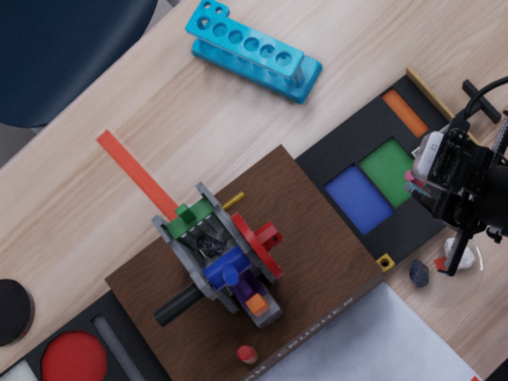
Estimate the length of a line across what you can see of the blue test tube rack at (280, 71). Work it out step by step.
True span ≈ 17.0 cm
Edge pixels: (189, 19), (312, 86)
Apparent span = √((312 - 189)² + (86 - 19)²) = 140 px
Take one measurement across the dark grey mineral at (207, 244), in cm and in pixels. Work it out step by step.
True span ≈ 2.9 cm
Edge pixels: (198, 238), (220, 253)
Apparent span = √((220 - 198)² + (253 - 238)²) = 27 px
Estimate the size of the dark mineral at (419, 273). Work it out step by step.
True span ≈ 3.0 cm
Edge pixels: (419, 260), (419, 286)
Apparent span = 286 - 260 = 26 px
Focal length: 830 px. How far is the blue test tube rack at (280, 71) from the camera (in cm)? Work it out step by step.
Distance = focal length · true span / apparent span = 830 · 17.0 / 140 = 100.8 cm
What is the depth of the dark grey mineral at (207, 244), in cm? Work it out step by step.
Distance = focal length · true span / apparent span = 830 · 2.9 / 27 = 89.1 cm
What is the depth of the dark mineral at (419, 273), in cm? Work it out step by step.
Distance = focal length · true span / apparent span = 830 · 3.0 / 26 = 95.8 cm
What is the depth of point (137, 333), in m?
0.934
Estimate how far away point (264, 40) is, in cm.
97.8
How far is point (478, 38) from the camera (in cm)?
100.8
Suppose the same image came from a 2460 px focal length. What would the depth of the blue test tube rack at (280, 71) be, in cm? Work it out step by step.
Distance = focal length · true span / apparent span = 2460 · 17.0 / 140 = 298.7 cm
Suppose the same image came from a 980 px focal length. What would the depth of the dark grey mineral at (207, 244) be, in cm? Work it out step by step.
Distance = focal length · true span / apparent span = 980 · 2.9 / 27 = 105.3 cm
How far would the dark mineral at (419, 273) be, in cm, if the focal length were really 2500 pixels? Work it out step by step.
Distance = focal length · true span / apparent span = 2500 · 3.0 / 26 = 288.5 cm
